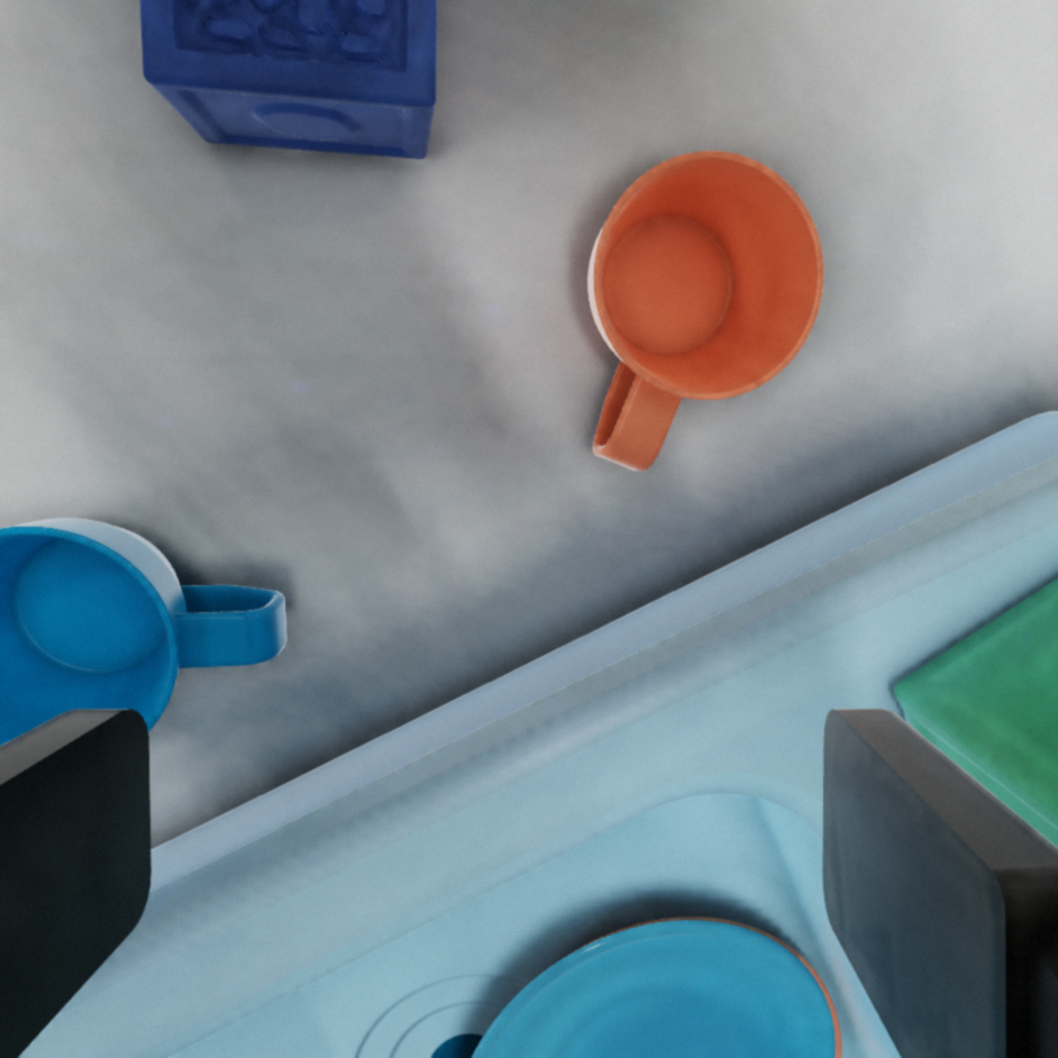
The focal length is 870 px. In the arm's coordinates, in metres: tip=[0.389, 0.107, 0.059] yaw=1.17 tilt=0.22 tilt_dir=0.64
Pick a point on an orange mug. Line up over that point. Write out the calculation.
Orange mug: pixel (683, 258)
Going straight down, the gripper lands at: (438, 514)
Error right in the image: about 0.067 m
Error up in the image: about 0.067 m
Image right, in the arm's axes = (cos(yaw), sin(yaw)) = (cos(1.17), sin(1.17)) = (0.390, 0.921)
Image up, in the arm's axes = (-sin(yaw), cos(yaw)) = (-0.921, 0.390)
Move = error right * image right + error up * image up = 0.067 * (0.390, 0.921) + 0.067 * (-0.921, 0.390) = (-0.036, 0.088) m
Goal = tip + move = (0.389, 0.107) + (-0.036, 0.088) = (0.353, 0.195) m
Length of the move = sqrt((-0.036)^2 + 0.088^2) = 0.095 m
Lined up already (within 0.02 m)? 0.095 >= 0.02, so no
